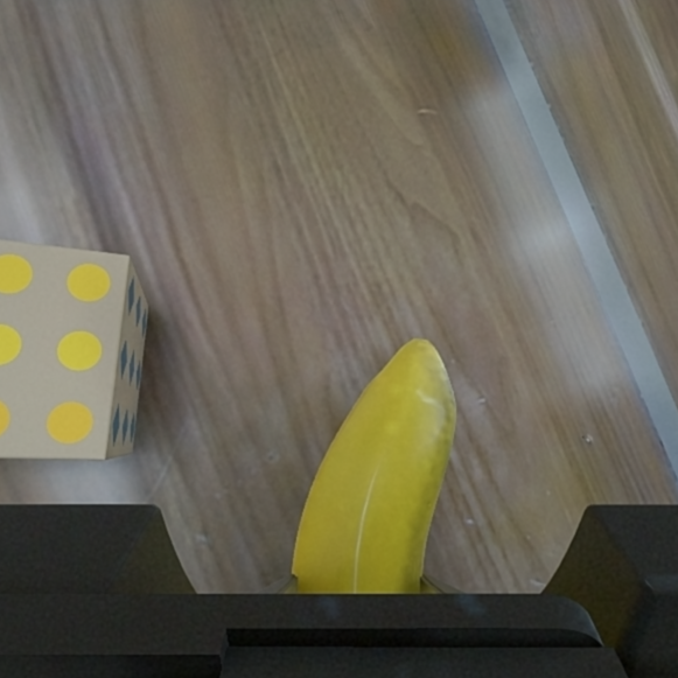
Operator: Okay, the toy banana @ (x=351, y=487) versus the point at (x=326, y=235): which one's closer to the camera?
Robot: The toy banana @ (x=351, y=487)
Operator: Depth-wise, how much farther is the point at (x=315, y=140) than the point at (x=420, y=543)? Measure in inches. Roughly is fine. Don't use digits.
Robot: Three inches
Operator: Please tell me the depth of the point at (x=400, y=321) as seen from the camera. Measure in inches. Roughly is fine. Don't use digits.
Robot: Nine inches
